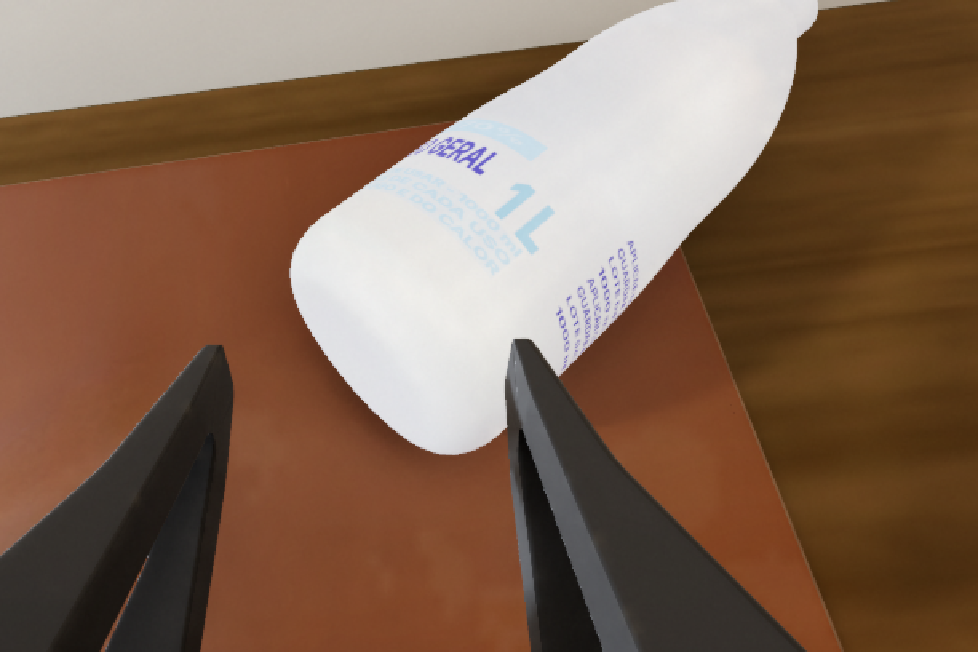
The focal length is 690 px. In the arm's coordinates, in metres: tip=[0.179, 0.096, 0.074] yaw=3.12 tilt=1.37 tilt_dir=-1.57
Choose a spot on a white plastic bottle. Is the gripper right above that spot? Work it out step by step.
White plastic bottle: at (464, 211)
Going straight down, the gripper lands at: (411, 525)
Error right in the image ≈ 0.021 m
Error up in the image ≈ 0.060 m
Image right, in the arm's axes = (cos(yaw), sin(yaw)) = (cos(3.12), sin(3.12)) = (-1.000, 0.022)
Image up, in the arm's axes = (-sin(yaw), cos(yaw)) = (-0.022, -1.000)
Move = error right * image right + error up * image up = 0.021 * (-1.000, 0.022) + 0.060 * (-0.022, -1.000) = (-0.022, -0.060) m
New position = tip + move = (0.179, 0.096) + (-0.022, -0.060) = (0.157, 0.036) m
Length of the move = sqrt((-0.022)^2 + (-0.060)^2) = 0.064 m
Lined up (within 0.02 m)? 0.064 >= 0.02, so no
